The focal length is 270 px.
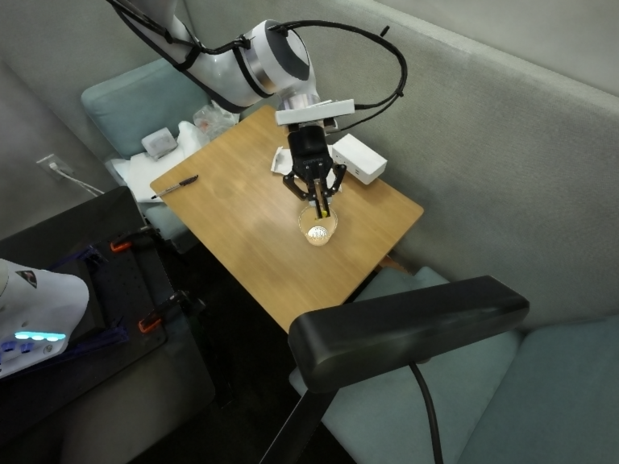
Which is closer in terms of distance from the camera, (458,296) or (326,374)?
(326,374)

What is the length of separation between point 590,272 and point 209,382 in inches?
33.71

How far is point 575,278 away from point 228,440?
4.306 ft

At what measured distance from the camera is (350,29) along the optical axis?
0.41m

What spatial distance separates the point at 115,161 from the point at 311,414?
1.41 metres

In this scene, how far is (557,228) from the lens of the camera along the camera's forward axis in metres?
0.59

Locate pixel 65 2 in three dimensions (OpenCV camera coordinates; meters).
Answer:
(-0.769, -0.723, 0.837)

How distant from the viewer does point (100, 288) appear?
0.58 m

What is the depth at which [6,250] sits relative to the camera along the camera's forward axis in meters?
0.64

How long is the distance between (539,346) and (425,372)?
1.002 feet

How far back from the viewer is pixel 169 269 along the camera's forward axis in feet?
4.78

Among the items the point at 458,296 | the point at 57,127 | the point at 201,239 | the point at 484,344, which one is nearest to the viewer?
the point at 458,296

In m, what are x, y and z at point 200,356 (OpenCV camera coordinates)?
(-0.218, 0.249, 0.530)

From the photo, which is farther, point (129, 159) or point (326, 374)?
point (129, 159)

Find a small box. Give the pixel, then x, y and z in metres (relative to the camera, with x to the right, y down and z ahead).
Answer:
[154, 146], at (-0.678, -0.375, 1.160)

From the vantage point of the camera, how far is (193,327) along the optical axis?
4.009 ft

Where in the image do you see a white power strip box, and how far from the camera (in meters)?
[367, 172], 0.678 meters

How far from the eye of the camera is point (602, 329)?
587mm

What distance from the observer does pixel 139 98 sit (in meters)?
1.06
